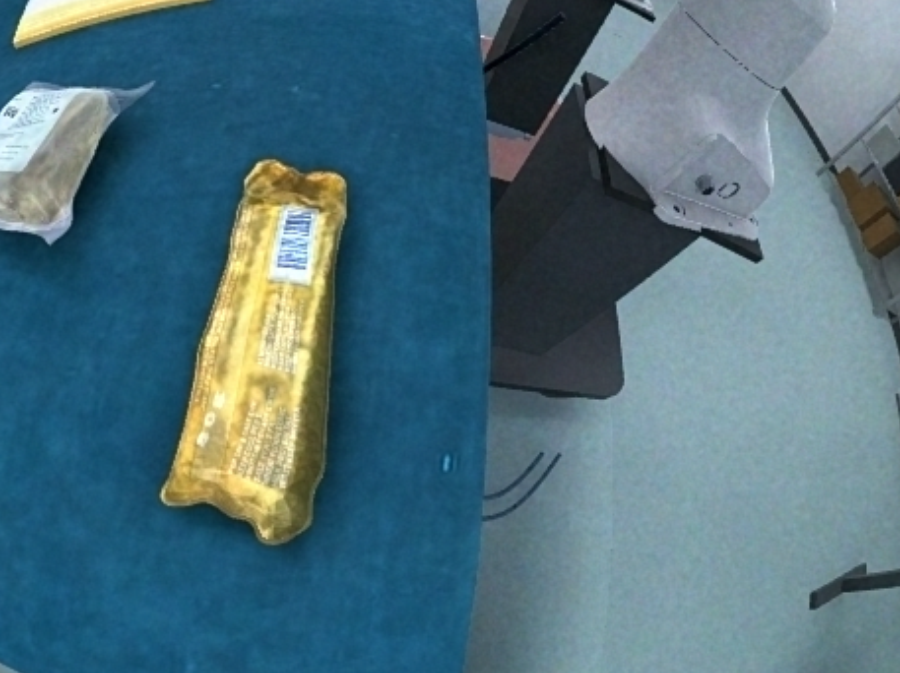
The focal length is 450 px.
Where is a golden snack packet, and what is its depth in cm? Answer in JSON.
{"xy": [247, 359], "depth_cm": 19.1}
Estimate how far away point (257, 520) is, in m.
0.169
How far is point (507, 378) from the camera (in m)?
0.909
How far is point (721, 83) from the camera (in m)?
0.240
